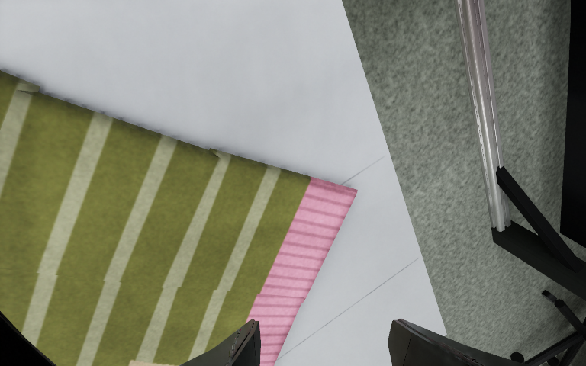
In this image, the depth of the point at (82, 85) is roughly 145 mm.
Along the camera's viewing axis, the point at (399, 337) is 112 mm out.
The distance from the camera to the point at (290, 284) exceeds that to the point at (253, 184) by 37 mm.
